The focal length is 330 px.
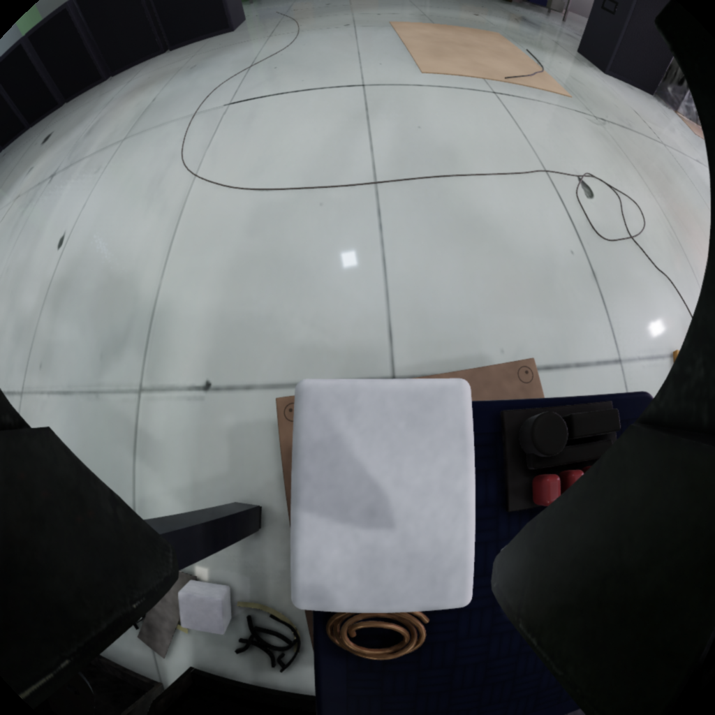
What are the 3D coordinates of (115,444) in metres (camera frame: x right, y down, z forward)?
(-0.484, 0.174, 0.521)

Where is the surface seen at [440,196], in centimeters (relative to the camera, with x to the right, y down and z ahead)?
(18.9, -36.8, 67.8)

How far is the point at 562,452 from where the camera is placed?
153 mm

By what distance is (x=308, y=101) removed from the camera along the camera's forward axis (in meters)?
0.853

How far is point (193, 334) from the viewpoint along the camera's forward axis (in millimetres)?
589

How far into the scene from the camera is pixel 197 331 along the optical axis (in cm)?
59.0

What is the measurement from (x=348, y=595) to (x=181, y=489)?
527mm

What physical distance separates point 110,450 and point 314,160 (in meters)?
0.820

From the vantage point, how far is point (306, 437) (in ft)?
0.368

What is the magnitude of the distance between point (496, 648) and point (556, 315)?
1.978ft

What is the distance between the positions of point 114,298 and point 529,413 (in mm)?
838

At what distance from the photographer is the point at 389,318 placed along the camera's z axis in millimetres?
582

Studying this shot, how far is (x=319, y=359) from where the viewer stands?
1.843 feet

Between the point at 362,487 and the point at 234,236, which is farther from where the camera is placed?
the point at 234,236

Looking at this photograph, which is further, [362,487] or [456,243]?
[456,243]

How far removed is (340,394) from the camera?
0.117 m

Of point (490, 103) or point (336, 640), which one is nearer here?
point (336, 640)

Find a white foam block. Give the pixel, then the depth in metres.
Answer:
(410, 484), 0.106 metres
